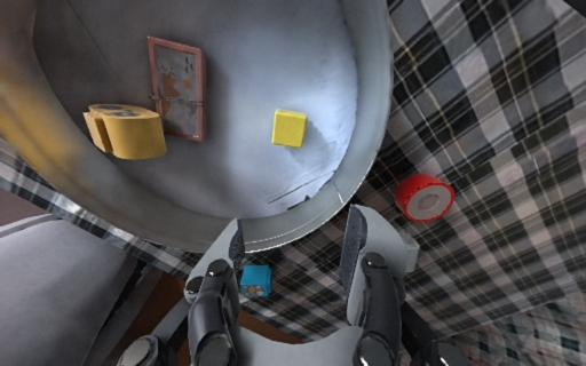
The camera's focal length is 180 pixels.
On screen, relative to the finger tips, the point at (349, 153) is higher.
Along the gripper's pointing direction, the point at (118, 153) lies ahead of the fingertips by 2.9 cm.
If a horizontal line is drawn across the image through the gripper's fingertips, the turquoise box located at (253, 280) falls below it.
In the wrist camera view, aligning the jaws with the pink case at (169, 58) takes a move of 9.7 cm to the left and 10.7 cm up.
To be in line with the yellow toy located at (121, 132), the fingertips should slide 12.5 cm to the left.
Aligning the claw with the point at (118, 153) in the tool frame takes 13.6 cm to the left and 4.2 cm up.
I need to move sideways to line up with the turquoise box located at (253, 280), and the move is 5.7 cm to the left.
